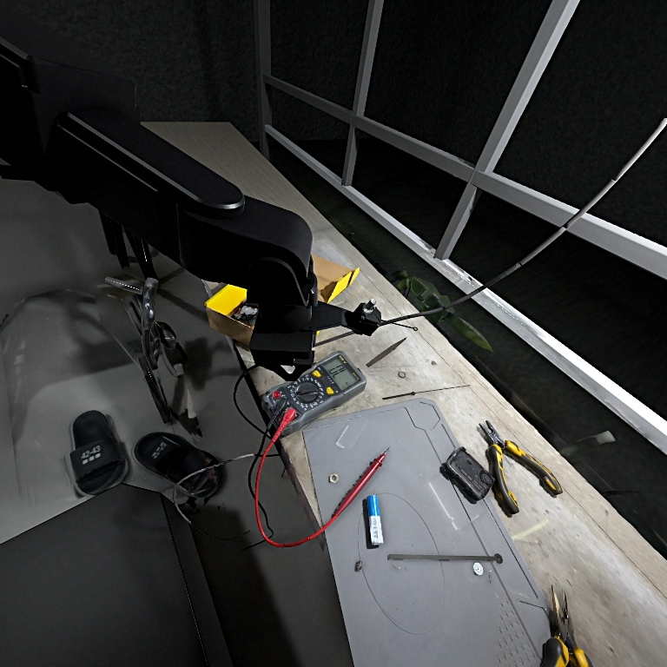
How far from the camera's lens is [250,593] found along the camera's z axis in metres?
0.700

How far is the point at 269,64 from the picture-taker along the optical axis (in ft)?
4.122

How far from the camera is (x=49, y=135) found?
0.225 metres

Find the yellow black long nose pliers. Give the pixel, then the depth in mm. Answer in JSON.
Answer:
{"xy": [558, 659], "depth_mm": 285}

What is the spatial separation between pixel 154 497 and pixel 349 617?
496mm

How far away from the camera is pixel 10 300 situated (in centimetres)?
117.3

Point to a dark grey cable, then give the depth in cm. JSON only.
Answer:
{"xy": [456, 302], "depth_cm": 35.3}

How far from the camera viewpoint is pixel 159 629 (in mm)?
480

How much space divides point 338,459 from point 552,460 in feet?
1.112

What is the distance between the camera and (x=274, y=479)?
0.872m

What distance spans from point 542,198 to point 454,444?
406 mm

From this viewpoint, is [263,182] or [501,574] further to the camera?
[263,182]

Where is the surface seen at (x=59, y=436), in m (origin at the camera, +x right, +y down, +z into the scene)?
(-0.829, 0.311, 0.869)

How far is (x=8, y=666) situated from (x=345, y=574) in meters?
0.569

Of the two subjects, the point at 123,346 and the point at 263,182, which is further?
the point at 123,346

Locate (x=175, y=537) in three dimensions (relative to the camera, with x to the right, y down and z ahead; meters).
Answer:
(-0.317, 0.407, 0.574)

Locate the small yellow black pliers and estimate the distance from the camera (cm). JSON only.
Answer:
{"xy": [520, 456], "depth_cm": 42.9}

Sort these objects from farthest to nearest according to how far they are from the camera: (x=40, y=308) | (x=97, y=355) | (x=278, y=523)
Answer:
(x=40, y=308), (x=97, y=355), (x=278, y=523)

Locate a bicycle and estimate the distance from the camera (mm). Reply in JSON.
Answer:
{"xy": [145, 322], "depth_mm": 751}

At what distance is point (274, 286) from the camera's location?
0.807ft

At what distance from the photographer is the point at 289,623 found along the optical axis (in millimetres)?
676

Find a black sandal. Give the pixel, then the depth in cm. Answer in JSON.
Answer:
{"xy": [105, 465], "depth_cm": 81.7}

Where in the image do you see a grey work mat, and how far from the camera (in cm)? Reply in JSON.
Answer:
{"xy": [509, 628], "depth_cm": 31.0}
